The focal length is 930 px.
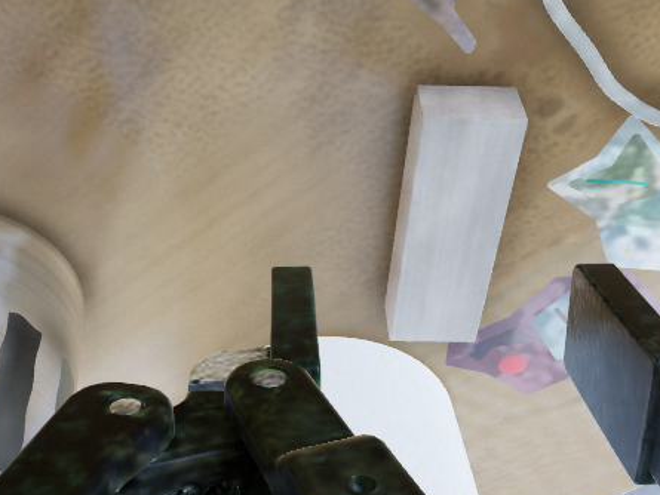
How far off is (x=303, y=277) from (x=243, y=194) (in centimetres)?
9.0

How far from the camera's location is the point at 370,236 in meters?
0.256

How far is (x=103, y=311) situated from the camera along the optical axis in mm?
270

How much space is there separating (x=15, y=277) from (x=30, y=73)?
0.167ft

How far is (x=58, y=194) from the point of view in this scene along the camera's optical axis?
24.1 centimetres

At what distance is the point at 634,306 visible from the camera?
0.149 meters

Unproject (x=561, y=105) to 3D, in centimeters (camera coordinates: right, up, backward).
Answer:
(5.7, 3.5, -23.1)

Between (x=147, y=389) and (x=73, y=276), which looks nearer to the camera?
(x=147, y=389)

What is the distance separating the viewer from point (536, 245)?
0.261 meters

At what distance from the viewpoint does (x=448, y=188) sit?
227mm

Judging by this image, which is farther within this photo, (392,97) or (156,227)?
(156,227)

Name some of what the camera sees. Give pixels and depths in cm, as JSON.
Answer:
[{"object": "wooden block", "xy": [445, 282], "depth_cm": 24.7}]

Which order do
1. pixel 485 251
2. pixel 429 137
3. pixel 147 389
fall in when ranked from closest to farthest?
pixel 147 389 < pixel 429 137 < pixel 485 251

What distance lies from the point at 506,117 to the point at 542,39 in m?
0.021

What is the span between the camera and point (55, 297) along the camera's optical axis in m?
0.239

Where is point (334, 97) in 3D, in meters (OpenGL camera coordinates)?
(0.001, 0.037, -0.226)

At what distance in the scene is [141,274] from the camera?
0.856 feet

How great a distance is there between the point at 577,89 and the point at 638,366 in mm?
106
